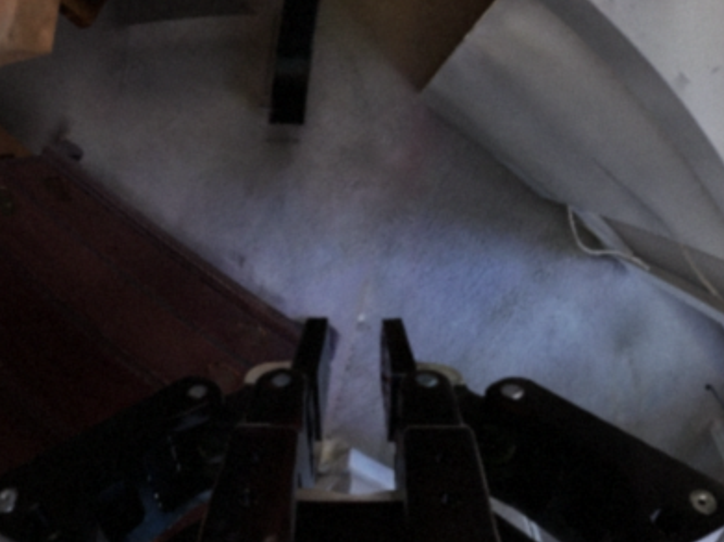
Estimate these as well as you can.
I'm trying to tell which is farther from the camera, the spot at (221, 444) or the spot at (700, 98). the spot at (700, 98)
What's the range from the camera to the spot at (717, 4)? 0.161 m
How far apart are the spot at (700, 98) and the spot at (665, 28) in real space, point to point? 0.050 m
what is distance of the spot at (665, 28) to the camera 0.172 m
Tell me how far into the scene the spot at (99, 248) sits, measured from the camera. 0.640 m
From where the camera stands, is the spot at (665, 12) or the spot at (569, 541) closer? the spot at (569, 541)
